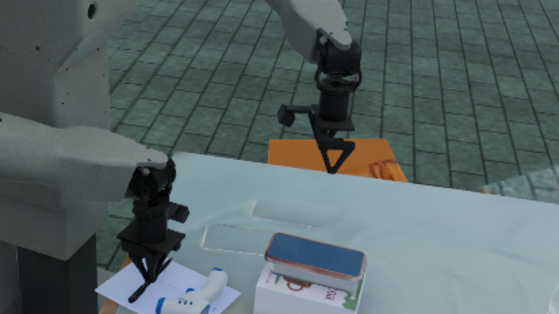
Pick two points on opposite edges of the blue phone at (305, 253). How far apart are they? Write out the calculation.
Physical span ~ 17.1 cm
Edges: (268, 245), (365, 268)
Span in the image = sqrt((365 - 268)**2 + (268 - 245)**2) = 100 px
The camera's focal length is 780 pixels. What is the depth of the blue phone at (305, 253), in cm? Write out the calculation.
Depth = focal length * physical span / span in the image = 780 * 17.1 / 100 = 133.4 cm
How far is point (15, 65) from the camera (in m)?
1.302
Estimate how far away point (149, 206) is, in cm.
136.1
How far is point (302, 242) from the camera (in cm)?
139.3
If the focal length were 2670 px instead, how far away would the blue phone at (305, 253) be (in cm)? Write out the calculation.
Depth = focal length * physical span / span in the image = 2670 * 17.1 / 100 = 456.6 cm
